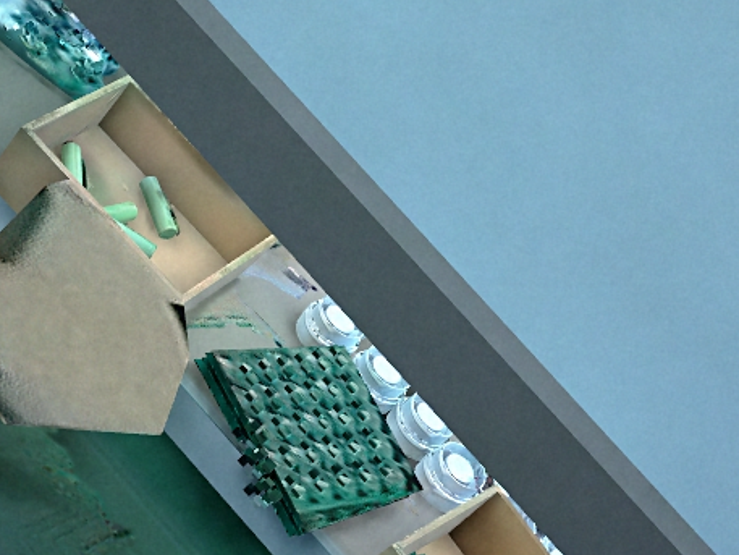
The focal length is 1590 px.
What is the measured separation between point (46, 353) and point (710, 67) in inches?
25.01

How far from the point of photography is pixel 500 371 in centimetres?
45.7

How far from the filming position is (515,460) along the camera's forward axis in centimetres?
46.4

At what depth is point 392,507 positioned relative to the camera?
3.684ft

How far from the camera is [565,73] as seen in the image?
0.44 meters

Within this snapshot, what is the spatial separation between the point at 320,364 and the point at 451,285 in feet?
2.18

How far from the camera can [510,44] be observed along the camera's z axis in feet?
1.45

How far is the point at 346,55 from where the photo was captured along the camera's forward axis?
18.30 inches

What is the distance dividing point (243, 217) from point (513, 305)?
708 millimetres

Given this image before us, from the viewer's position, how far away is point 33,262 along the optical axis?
100.2 centimetres

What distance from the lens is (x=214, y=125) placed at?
1.562 ft

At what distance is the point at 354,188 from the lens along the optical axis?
1.522 ft

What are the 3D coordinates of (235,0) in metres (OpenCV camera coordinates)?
(-0.040, -0.082, 0.476)

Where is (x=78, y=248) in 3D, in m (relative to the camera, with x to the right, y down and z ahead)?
(-0.188, -0.019, 1.023)

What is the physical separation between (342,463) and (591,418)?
624mm

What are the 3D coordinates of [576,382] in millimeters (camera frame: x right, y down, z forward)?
(60, 30, 463)
